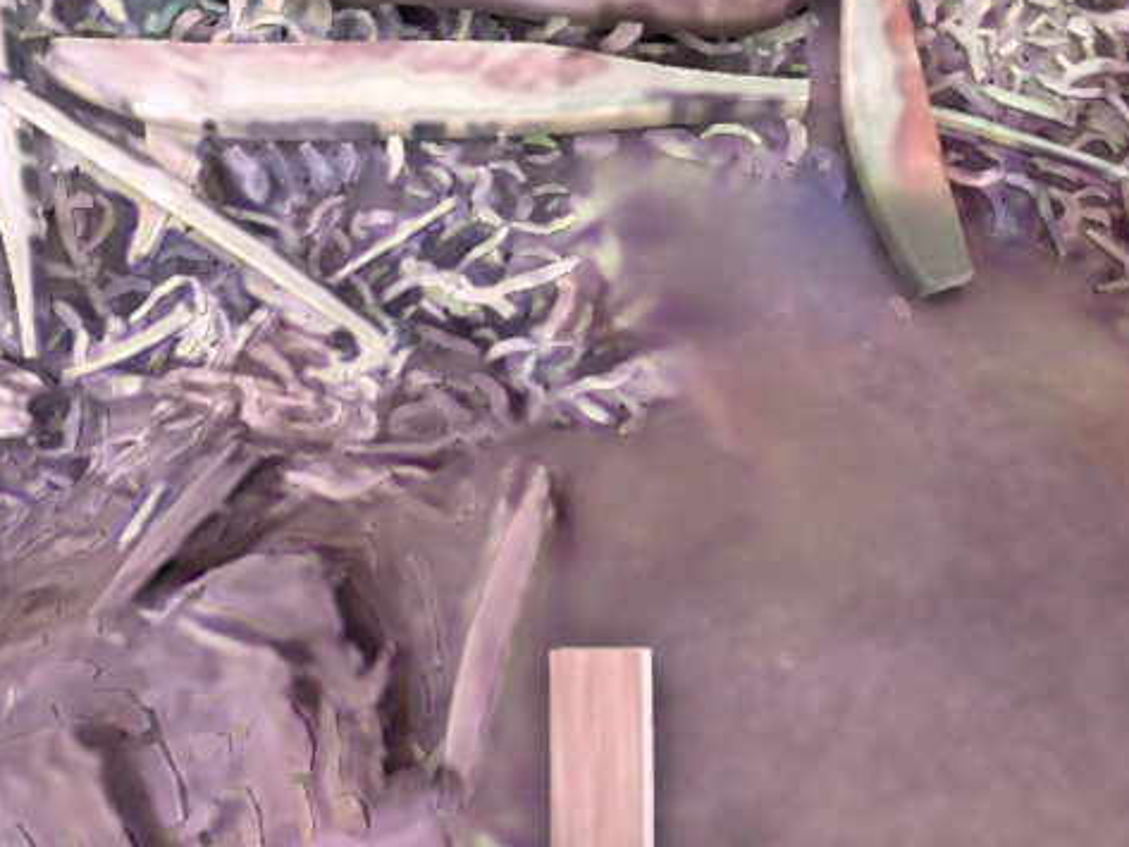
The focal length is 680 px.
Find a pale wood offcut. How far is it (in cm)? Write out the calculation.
Position in the image: (492, 72)
Edges: (60, 87), (808, 95)
Apparent size = √((808 − 60)² + (95 − 87)²) = 748 px
True size ≈ 26.4 cm
Depth = focal length × true size / apparent size = 680 × 26.4 / 748 = 24.0 cm
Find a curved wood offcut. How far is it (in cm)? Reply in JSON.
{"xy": [884, 137], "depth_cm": 20.8}
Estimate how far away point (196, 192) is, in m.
0.244
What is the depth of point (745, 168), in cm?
22.5
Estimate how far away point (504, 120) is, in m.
0.230
